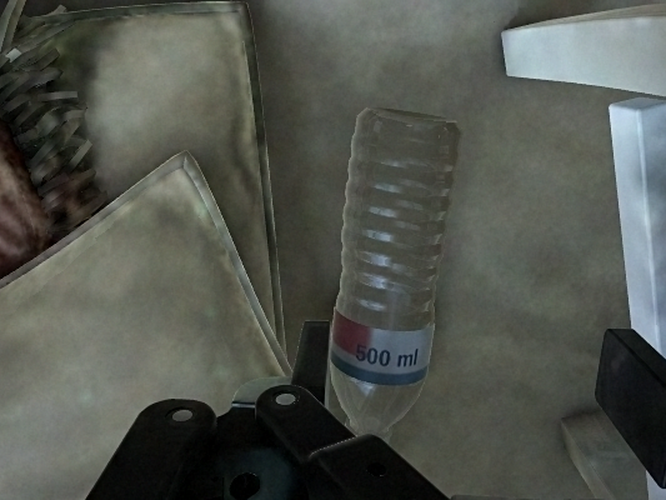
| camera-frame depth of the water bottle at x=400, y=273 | 12.9 inches |
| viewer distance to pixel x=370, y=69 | 13.9 inches |
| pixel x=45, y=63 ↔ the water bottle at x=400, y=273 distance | 7.9 inches |
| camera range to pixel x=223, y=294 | 10.1 inches |
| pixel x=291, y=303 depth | 15.9 inches |
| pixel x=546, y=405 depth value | 16.7 inches |
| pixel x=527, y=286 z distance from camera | 15.4 inches |
